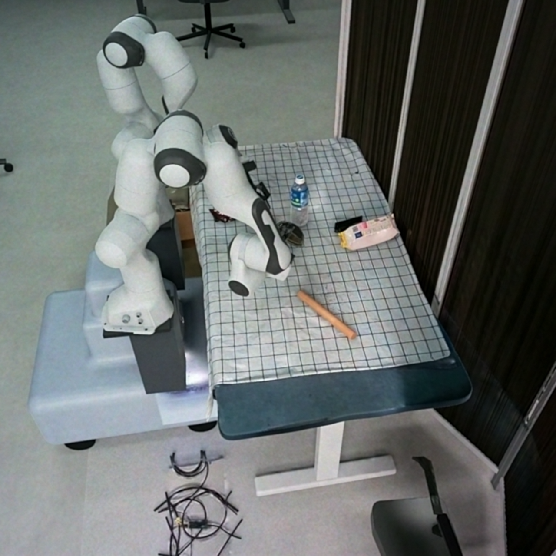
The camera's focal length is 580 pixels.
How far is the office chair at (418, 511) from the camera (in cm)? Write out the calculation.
Physical size ~ 21.8 cm
Edge pixels: (371, 528), (445, 503)
Apparent size = sqrt((445 - 371)**2 + (528 - 503)**2) = 78 px
Depth = focal length * physical size / apparent size = 580 * 21.8 / 78 = 162.1 cm
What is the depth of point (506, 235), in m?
1.61
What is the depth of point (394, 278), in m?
1.93
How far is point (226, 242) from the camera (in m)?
2.07
